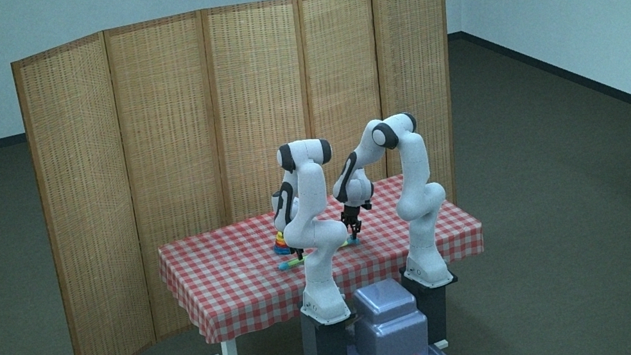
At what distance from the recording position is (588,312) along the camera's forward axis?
4.91 m

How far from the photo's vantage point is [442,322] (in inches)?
162.12

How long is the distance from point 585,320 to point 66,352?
2749 mm

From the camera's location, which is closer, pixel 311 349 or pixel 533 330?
pixel 311 349

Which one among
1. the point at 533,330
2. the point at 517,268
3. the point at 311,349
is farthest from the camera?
the point at 517,268

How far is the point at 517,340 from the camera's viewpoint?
4737 millimetres

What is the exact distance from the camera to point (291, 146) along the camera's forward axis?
11.925 feet

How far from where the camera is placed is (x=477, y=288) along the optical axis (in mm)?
5204

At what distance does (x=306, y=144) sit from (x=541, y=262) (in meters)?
2.31

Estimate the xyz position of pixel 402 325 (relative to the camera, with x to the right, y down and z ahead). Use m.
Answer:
(0.357, 0.607, 3.790)

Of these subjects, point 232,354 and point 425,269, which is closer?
point 425,269

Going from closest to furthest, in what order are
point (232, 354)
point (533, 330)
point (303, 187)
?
1. point (303, 187)
2. point (232, 354)
3. point (533, 330)

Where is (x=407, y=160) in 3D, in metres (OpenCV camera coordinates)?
(0.377, -0.071, 3.800)

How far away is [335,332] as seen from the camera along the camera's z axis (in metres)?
3.86

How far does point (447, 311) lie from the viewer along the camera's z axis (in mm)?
5024

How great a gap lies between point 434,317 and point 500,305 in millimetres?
1063

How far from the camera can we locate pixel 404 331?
12.440 ft

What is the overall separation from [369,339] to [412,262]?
1.282ft

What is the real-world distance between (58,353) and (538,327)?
8.323 feet

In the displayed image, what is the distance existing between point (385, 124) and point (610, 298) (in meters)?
2.00

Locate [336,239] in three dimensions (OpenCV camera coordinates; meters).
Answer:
(0.081, 0.244, 3.661)

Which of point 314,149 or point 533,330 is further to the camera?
point 533,330

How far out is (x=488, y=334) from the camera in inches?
189.18
